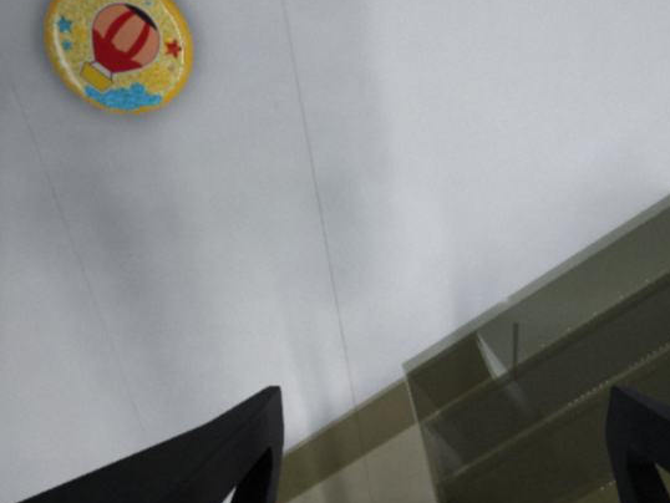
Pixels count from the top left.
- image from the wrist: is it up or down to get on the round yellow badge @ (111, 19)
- Up
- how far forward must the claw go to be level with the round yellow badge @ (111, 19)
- Approximately 9.0 cm
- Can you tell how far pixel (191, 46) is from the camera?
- Approximately 22.3 cm
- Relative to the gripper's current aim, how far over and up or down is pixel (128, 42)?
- Left 9.4 cm, then up 7.1 cm
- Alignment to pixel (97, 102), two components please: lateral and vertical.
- Left 10.7 cm, then up 5.2 cm
